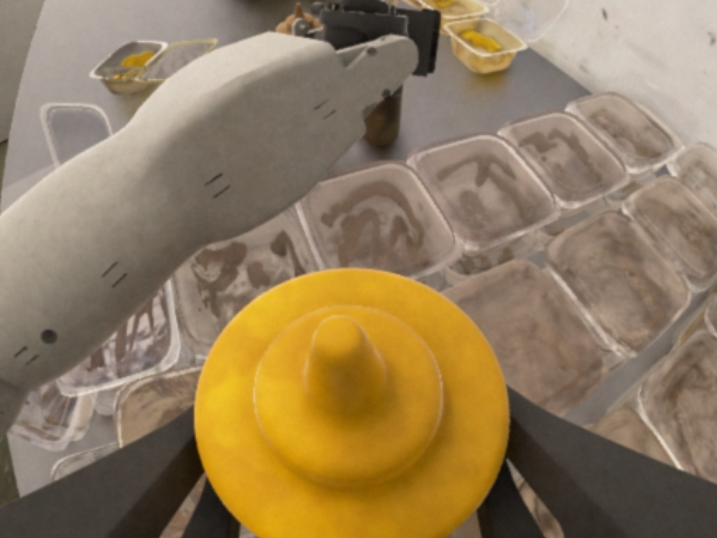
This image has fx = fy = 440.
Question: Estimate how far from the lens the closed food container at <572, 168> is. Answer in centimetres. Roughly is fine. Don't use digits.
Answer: Forty-one centimetres

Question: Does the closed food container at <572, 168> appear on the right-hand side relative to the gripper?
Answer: Yes

